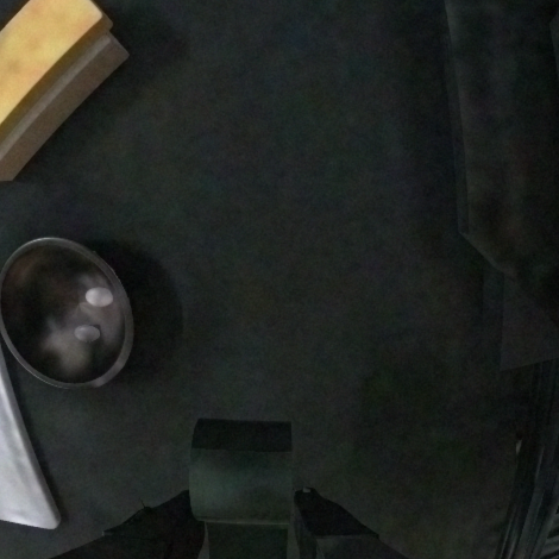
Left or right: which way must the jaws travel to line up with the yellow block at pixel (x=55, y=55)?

From the hand's current position, the yellow block at pixel (x=55, y=55) is to the left.

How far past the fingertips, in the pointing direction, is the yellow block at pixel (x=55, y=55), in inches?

The yellow block at pixel (x=55, y=55) lies ahead of the gripper tips, along the gripper axis, by 1.5 in.

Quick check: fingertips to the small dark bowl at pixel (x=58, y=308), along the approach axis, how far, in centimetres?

The forward distance from the fingertips along the tool axis to the small dark bowl at pixel (x=58, y=308) is 6.8 cm.

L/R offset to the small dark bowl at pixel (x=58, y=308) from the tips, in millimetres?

Measured left/right from the fingertips, the small dark bowl at pixel (x=58, y=308) sits 81 mm to the left.

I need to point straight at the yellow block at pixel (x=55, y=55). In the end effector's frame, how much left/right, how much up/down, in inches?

The sideways and vertical offset from the gripper's axis to the yellow block at pixel (x=55, y=55) is 2.4 in to the left and 4.7 in up.

